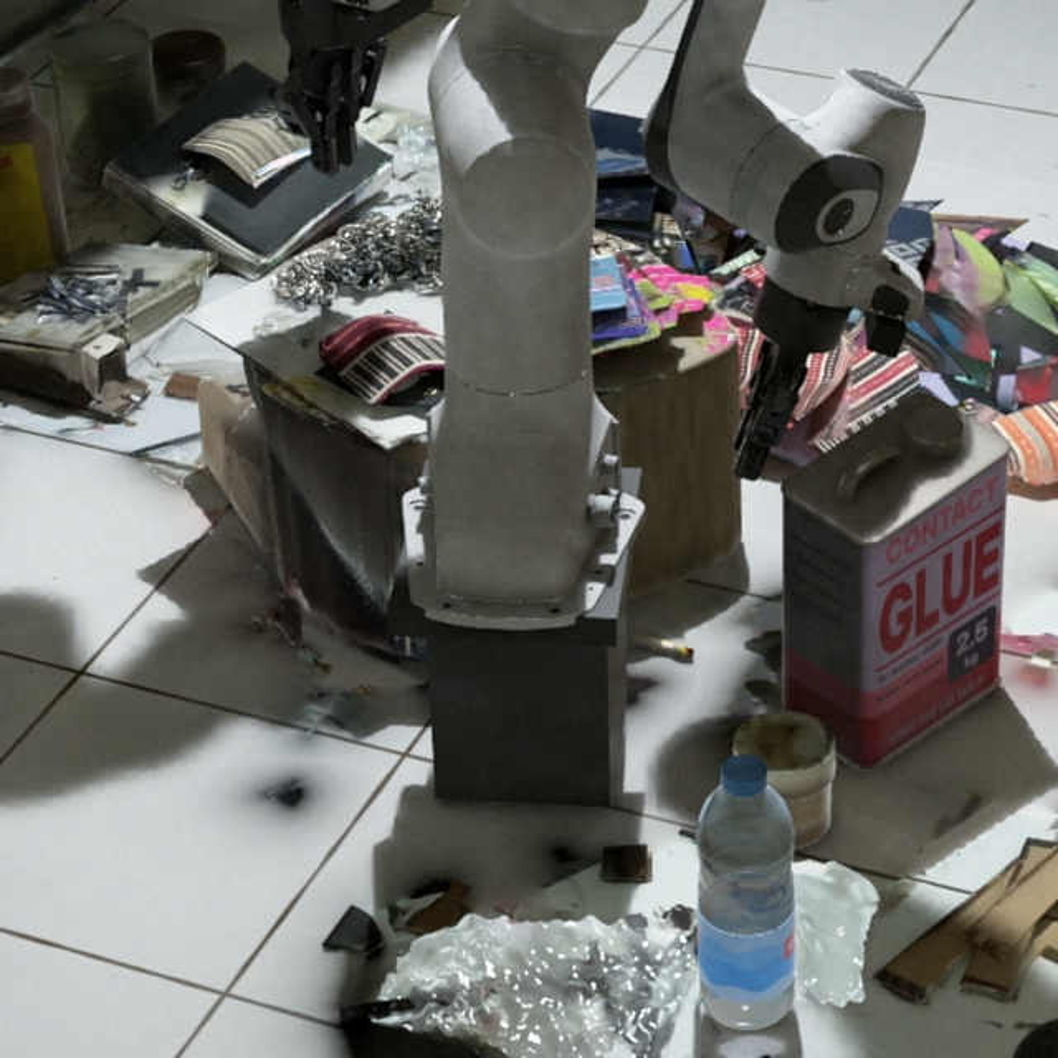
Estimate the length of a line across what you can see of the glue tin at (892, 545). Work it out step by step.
True size ~ 28.8 cm
Opposite edges: (883, 765), (898, 403)
Size in the image = sqrt((898 - 883)**2 + (765 - 403)**2) = 362 px
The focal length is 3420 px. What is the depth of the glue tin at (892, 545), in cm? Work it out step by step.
Distance = focal length * true size / size in the image = 3420 * 28.8 / 362 = 272.1 cm
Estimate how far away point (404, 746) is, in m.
2.776
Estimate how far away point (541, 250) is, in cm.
237.9
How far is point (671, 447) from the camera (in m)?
2.870
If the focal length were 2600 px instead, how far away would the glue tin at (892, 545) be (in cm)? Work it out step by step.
Distance = focal length * true size / size in the image = 2600 * 28.8 / 362 = 206.9 cm
